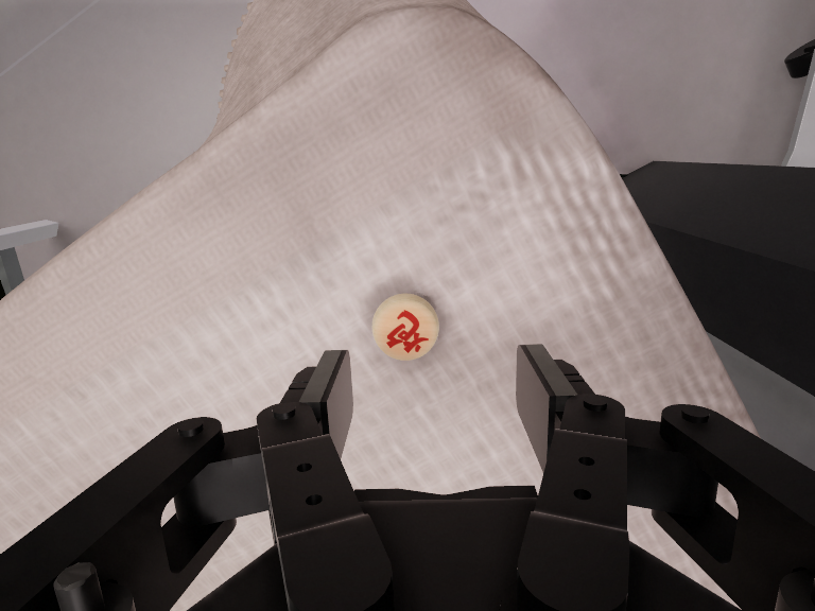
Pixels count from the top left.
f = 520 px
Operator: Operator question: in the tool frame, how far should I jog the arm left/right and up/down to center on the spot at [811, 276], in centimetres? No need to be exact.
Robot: Right: 28 cm, down: 2 cm.
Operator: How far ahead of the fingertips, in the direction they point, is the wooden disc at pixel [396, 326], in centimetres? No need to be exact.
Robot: About 3 cm.
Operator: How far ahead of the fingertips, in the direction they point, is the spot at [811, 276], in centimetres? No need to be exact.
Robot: About 23 cm.
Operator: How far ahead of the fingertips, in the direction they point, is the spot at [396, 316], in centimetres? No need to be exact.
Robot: About 3 cm.
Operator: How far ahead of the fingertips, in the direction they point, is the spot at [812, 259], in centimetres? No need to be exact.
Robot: About 24 cm.
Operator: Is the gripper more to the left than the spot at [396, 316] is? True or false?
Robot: False.
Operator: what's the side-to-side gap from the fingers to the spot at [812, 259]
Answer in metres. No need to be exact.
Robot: Right: 0.29 m.
